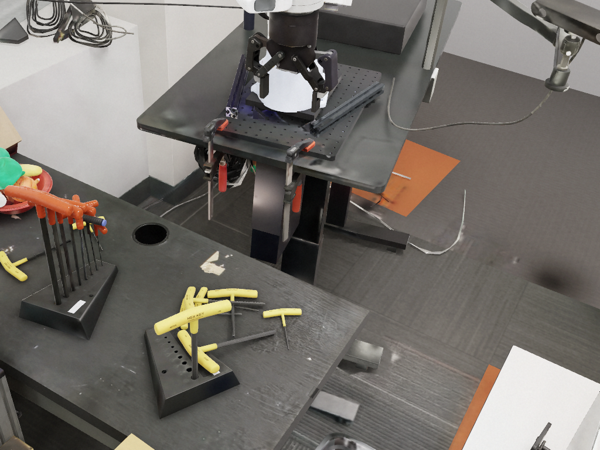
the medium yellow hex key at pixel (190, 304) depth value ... 1.32 m
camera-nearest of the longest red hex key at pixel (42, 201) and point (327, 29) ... the longest red hex key at pixel (42, 201)
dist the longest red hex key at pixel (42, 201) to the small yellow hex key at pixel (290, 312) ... 0.53 m
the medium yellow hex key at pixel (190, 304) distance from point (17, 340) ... 0.33 m
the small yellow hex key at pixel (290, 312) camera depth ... 1.37 m
